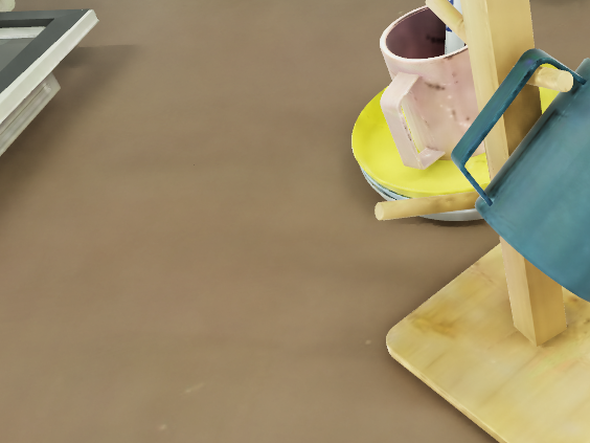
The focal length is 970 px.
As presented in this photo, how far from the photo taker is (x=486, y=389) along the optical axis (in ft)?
1.949

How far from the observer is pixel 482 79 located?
1.607 feet

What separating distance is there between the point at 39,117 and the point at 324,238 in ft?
1.252

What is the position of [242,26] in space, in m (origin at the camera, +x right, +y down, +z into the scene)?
(-0.055, -0.206, 1.038)

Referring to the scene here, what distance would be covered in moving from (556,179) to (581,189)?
0.042 feet

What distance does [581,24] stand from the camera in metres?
0.886

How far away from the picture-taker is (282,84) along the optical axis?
36.76 inches

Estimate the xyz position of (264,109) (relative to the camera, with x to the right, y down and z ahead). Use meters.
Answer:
(-0.028, -0.104, 0.909)

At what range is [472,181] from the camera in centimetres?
47.1

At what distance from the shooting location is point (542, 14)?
3.003ft

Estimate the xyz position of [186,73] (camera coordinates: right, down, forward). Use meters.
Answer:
(-0.107, -0.148, 0.992)

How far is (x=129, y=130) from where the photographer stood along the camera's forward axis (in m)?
0.939

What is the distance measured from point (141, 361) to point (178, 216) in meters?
0.154

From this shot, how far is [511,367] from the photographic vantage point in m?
0.601

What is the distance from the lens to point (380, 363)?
0.647 metres

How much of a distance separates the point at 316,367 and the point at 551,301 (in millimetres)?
168
